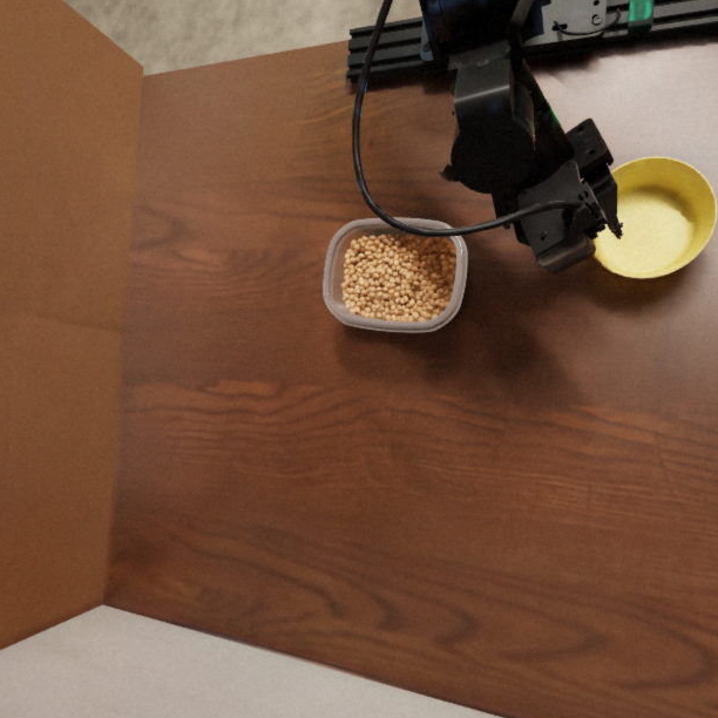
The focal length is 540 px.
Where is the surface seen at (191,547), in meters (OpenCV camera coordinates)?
(-0.235, 0.267, 0.766)

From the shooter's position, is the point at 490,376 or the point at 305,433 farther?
the point at 305,433

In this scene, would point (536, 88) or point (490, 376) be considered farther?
point (490, 376)

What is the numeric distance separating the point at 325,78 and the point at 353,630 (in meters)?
0.712

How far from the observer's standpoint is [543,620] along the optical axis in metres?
0.568

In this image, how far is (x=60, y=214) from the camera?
74.3 centimetres

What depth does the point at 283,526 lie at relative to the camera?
2.327 ft

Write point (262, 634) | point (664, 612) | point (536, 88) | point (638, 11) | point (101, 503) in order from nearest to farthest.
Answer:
point (536, 88) < point (664, 612) < point (638, 11) < point (262, 634) < point (101, 503)

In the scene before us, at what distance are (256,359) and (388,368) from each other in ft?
0.636

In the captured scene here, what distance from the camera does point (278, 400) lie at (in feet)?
2.389

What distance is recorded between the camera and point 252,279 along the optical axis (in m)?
0.761

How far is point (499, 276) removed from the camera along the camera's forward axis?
2.042 feet

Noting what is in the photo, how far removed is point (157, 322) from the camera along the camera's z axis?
823mm

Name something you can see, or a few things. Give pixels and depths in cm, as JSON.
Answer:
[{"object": "beige grains", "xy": [406, 313], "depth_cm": 60.9}]

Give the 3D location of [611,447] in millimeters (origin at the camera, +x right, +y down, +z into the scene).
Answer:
(269, 95, 557)

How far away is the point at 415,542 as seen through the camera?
63.4 centimetres

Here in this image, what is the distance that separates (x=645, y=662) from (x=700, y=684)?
51 mm

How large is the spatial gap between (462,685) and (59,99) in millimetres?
879
